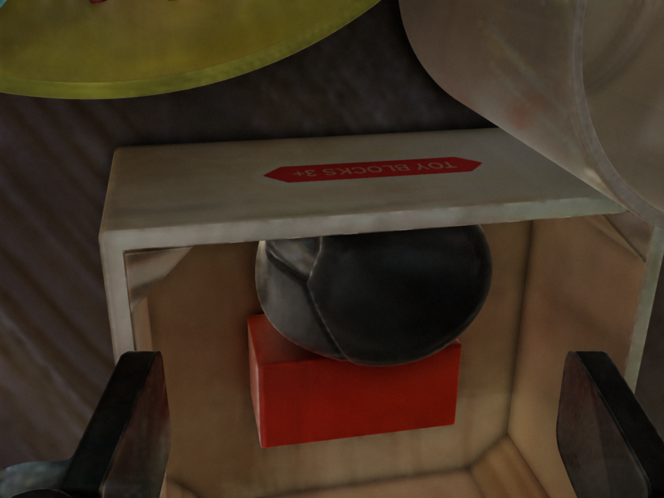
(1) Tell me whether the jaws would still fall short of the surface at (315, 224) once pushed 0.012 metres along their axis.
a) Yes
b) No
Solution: a
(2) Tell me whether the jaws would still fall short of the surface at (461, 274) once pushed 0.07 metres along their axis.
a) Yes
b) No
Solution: b
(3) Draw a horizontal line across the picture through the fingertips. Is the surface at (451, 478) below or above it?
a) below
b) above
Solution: a
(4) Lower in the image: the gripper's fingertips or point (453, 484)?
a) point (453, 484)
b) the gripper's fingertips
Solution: a
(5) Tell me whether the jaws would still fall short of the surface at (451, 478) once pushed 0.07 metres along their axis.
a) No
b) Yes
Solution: b
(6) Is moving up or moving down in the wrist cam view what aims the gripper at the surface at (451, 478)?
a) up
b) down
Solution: b
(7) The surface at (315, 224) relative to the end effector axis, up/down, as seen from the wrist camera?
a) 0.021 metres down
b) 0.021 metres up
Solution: b
